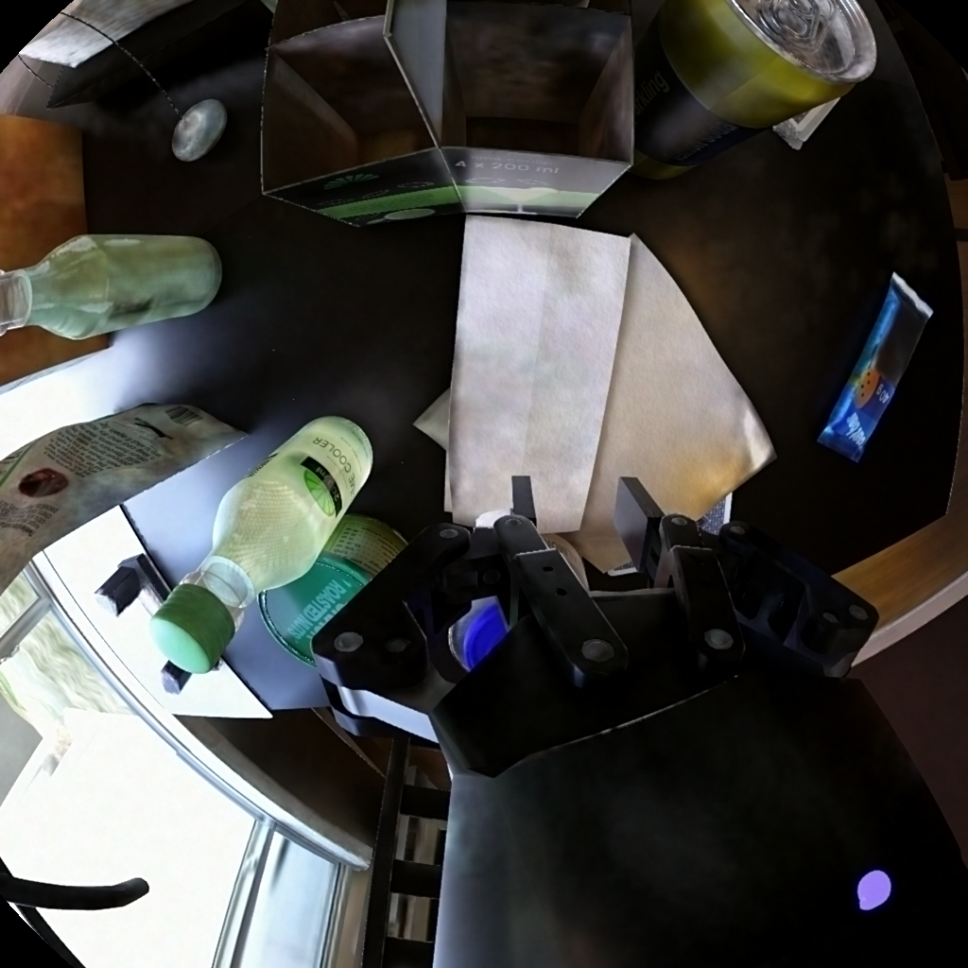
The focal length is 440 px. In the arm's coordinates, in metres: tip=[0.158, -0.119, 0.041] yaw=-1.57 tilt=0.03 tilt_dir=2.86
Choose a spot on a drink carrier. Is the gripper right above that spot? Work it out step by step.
Drink carrier: at (391, 112)
Where the gripper would land: (553, 439)
Error right in the picture ~ -0.080 m
Error up in the picture ~ 0.171 m
Picture right, in the arm's axes = (cos(yaw), sin(yaw)) = (cos(-1.57), sin(-1.57)) = (0.001, -1.000)
Picture up, in the arm's axes = (-sin(yaw), cos(yaw)) = (1.000, 0.001)
Move = error right * picture right + error up * picture up = -0.080 * (0.001, -1.000) + 0.171 * (1.000, 0.001) = (0.171, 0.080) m
Goal = tip + move = (0.158, -0.119) + (0.171, 0.080) = (0.329, -0.039) m
Length of the move = sqrt(0.171**2 + 0.080**2) = 0.189 m
Lined up (within 0.02 m)? 0.189 >= 0.02, so no
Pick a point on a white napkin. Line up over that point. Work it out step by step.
White napkin: at (561, 367)
Where the gripper would land: (553, 439)
Error right in the picture ~ 0.003 m
Error up in the picture ~ 0.040 m
Picture right, in the arm's axes = (cos(yaw), sin(yaw)) = (cos(-1.57), sin(-1.57)) = (0.001, -1.000)
Picture up, in the arm's axes = (-sin(yaw), cos(yaw)) = (1.000, 0.001)
Move = error right * picture right + error up * picture up = 0.003 * (0.001, -1.000) + 0.040 * (1.000, 0.001) = (0.040, -0.003) m
Goal = tip + move = (0.158, -0.119) + (0.040, -0.003) = (0.198, -0.122) m
Length of the move = sqrt(0.040**2 + (-0.003)**2) = 0.040 m
Lined up before moving (within 0.02 m)? 0.040 >= 0.02, so no
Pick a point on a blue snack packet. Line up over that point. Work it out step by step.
Blue snack packet: at (871, 399)
Where the gripper would land: (553, 439)
Error right in the picture ~ 0.220 m
Error up in the picture ~ 0.041 m
Picture right, in the arm's axes = (cos(yaw), sin(yaw)) = (cos(-1.57), sin(-1.57)) = (0.001, -1.000)
Picture up, in the arm's axes = (-sin(yaw), cos(yaw)) = (1.000, 0.001)
Move = error right * picture right + error up * picture up = 0.220 * (0.001, -1.000) + 0.041 * (1.000, 0.001) = (0.041, -0.220) m
Goal = tip + move = (0.158, -0.119) + (0.041, -0.220) = (0.199, -0.339) m
Length of the move = sqrt(0.041**2 + (-0.220)**2) = 0.224 m
Lined up before moving (within 0.02 m)? 0.224 >= 0.02, so no
